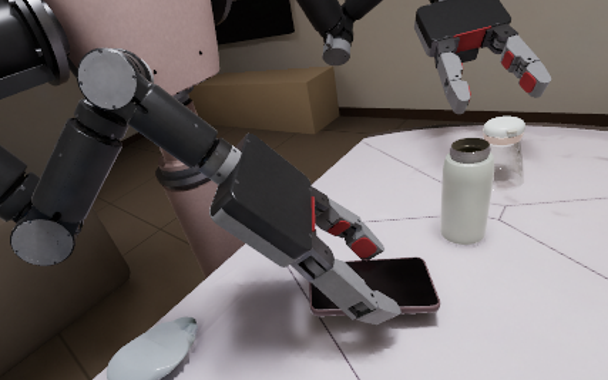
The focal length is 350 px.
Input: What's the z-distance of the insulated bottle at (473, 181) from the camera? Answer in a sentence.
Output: In this image, the depth of the insulated bottle at (473, 181) is roughly 53.8 cm.
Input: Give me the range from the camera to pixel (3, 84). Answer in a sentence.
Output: Pixel (3, 84) appears at a camera distance of 43.2 cm.
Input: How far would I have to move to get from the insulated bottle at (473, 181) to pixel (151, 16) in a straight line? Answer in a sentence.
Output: Measured point to point, the insulated bottle at (473, 181) and pixel (151, 16) are 54.9 cm apart.
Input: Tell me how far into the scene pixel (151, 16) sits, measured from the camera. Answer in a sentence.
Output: Seen from the camera, pixel (151, 16) lies at a depth of 54.1 cm.
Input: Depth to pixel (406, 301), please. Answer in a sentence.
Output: The camera is separated from pixel (406, 301) by 47.2 cm.
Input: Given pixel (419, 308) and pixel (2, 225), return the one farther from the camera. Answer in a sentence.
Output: Between pixel (419, 308) and pixel (2, 225), the more distant from the lens is pixel (2, 225).
